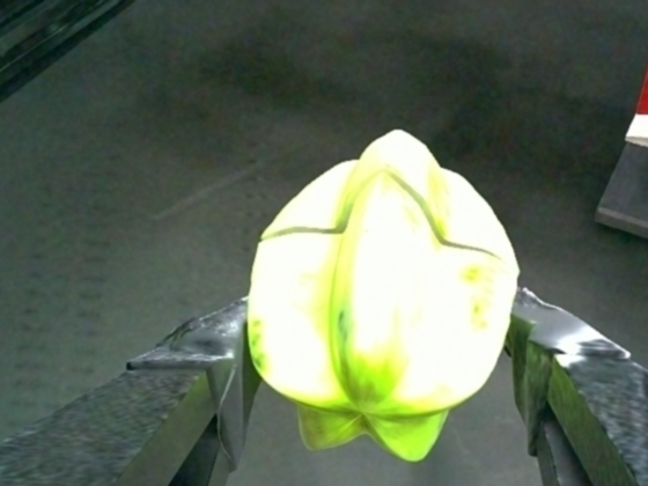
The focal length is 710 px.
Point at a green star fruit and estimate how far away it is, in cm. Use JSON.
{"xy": [406, 351], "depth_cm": 11.3}
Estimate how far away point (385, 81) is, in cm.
34.6
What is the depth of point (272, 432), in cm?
21.9
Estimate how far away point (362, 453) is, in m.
0.214
